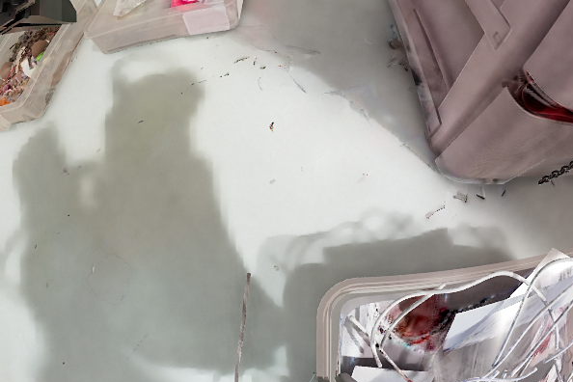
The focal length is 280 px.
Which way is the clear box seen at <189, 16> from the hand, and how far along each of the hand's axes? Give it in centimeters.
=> left 9.1, up 15.7 and forward 12.4
